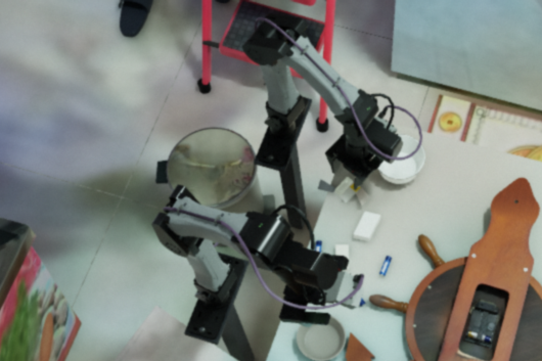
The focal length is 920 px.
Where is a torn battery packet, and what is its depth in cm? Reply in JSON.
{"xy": [347, 191], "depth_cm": 222.5}
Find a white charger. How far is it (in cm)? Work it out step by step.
Position in the image: (367, 232)
Edges: (359, 240), (373, 213)
Size in pixels = √((373 − 359)² + (240 − 213)²) = 30 px
Physical size ≈ 7.0 cm
Distance = focal length × physical size / size in pixels = 920 × 7.0 / 30 = 214.7 cm
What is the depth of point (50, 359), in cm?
248.2
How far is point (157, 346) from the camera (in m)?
2.32
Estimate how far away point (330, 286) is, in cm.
160.5
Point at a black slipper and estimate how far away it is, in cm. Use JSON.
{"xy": [129, 28], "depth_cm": 308.1}
